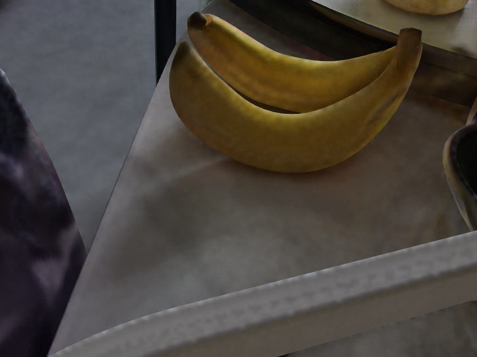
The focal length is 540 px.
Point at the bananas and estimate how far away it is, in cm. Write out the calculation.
Location: (227, 120)
Edge pixels: (169, 86), (400, 103)
Size in the image = sqrt((400 - 169)^2 + (103 - 86)^2) = 232 px
Real size: about 11.8 cm
Distance = focal length * real size / size in the image = 540 * 11.8 / 232 = 27.5 cm
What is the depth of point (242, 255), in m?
0.271
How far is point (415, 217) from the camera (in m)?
0.296
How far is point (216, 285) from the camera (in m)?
0.259
